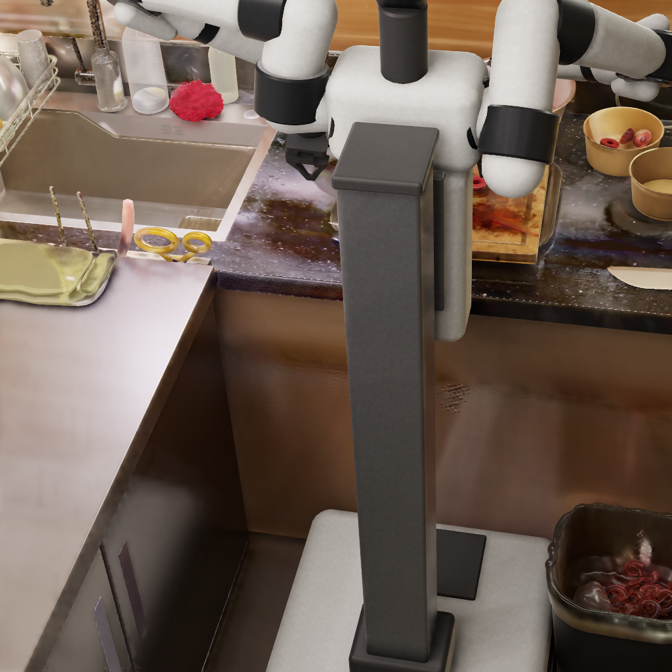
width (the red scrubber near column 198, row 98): 0.10 m
